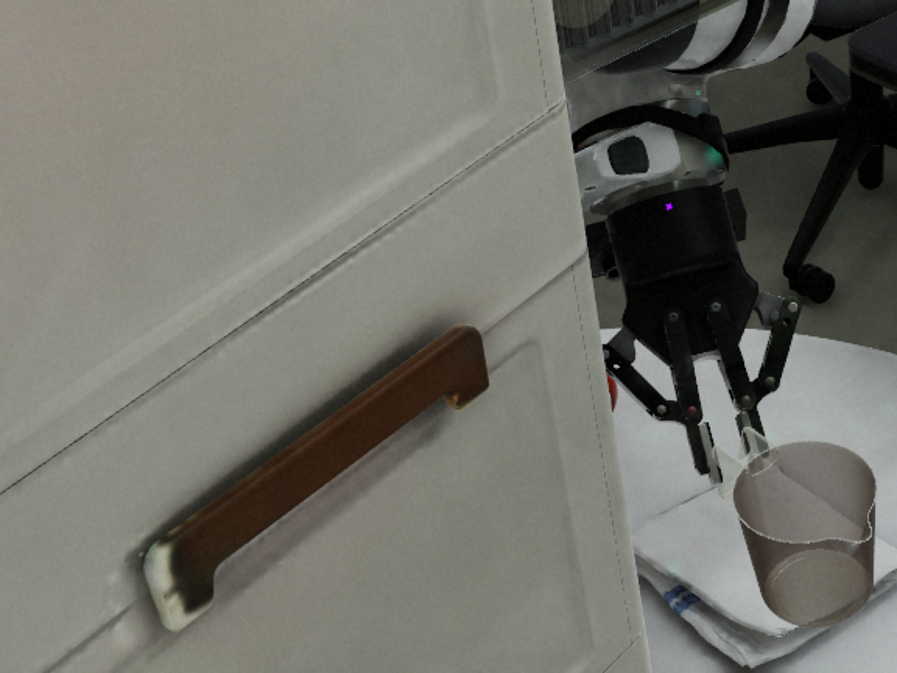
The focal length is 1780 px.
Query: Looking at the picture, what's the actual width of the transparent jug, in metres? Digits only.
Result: 0.07
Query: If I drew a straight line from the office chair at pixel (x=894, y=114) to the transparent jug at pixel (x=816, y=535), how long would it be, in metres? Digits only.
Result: 1.95
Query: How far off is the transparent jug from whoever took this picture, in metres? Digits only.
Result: 1.08
